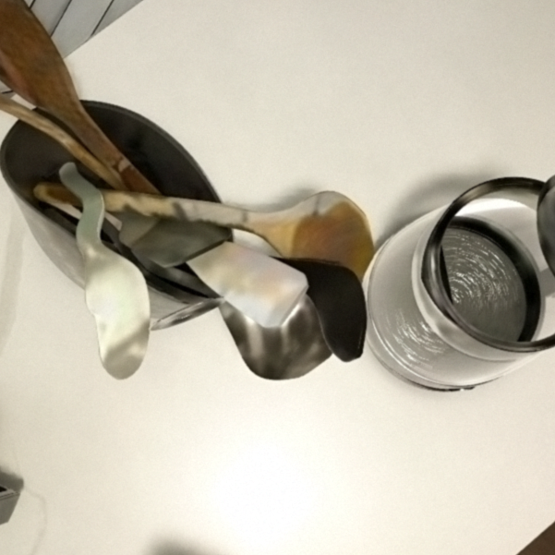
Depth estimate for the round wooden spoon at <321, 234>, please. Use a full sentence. In camera coordinates, the round wooden spoon at <321, 234> has a depth of 614mm.
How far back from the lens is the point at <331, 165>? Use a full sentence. The depth of the point at <331, 165> is 802mm.
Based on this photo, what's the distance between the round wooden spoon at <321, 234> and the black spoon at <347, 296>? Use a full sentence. Measured in 3D, the distance from the round wooden spoon at <321, 234> to the black spoon at <347, 296> is 85mm.
